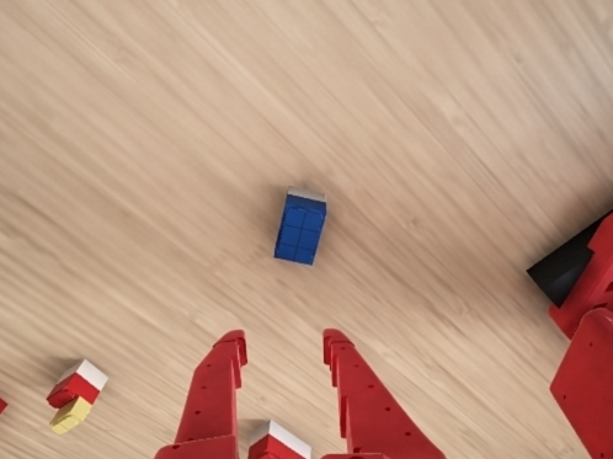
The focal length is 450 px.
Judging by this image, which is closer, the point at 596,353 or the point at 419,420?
the point at 596,353

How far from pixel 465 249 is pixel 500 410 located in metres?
0.10

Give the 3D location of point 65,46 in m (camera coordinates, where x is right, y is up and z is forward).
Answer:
(-0.085, 0.065, 0.163)

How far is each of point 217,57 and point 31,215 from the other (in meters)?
0.10

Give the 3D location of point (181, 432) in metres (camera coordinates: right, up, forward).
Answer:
(-0.032, -0.052, 0.112)

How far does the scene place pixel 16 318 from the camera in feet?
0.70

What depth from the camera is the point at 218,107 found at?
0.17m

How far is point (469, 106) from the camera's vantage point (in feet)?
0.55

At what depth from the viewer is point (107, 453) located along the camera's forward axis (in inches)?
10.00

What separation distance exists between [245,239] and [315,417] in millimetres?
113

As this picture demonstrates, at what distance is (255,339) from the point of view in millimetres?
216

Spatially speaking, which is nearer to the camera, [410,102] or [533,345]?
[410,102]

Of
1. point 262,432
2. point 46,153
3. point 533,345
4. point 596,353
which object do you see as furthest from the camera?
point 262,432

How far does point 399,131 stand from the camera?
0.17 m

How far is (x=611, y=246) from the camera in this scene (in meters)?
0.17

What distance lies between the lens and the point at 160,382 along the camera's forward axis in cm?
23.0

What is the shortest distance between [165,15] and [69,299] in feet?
0.44

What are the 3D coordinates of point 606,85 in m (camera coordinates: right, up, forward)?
(0.109, 0.052, 0.164)

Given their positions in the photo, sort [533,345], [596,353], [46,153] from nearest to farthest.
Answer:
[596,353] → [46,153] → [533,345]

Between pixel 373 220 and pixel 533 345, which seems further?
pixel 533 345

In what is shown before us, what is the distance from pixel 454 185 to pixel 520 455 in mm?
174

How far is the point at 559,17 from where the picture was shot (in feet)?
0.51

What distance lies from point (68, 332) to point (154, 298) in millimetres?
50
